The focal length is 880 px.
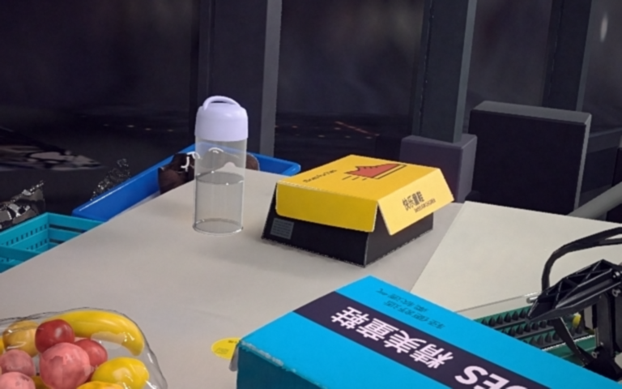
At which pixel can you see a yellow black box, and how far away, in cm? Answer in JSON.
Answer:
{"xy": [344, 201], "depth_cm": 99.3}

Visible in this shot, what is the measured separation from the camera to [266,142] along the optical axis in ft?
6.906

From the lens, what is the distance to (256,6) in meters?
2.013

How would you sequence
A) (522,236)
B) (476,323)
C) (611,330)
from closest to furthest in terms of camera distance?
(476,323), (611,330), (522,236)

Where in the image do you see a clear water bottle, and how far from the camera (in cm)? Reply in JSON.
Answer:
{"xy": [210, 218], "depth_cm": 106.4}

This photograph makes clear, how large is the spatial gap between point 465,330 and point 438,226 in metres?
0.597

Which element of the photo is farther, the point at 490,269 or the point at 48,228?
the point at 48,228

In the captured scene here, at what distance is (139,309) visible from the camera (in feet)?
2.787

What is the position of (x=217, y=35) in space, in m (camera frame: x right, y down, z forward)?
(-0.221, -0.376, 2.079)

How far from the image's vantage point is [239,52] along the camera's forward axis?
6.757 feet

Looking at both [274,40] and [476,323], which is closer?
[476,323]

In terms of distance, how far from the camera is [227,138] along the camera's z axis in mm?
1038

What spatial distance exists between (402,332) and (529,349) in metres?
0.082

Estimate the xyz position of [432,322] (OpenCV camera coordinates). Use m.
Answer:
(0.082, 0.087, 0.597)

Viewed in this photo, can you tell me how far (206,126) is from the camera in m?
1.037

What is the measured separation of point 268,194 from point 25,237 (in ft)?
1.142

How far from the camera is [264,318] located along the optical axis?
84.8cm

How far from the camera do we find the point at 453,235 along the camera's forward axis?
3.747ft

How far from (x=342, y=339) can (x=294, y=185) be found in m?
0.461
